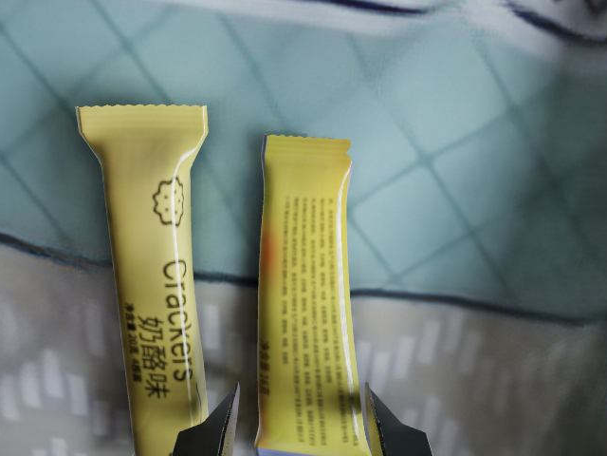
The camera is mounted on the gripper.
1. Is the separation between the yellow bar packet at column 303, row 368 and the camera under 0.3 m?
Yes
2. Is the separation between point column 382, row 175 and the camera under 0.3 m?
Yes
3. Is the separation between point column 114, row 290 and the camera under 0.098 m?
No
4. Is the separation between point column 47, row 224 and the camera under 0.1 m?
No
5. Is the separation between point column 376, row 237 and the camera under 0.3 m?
Yes
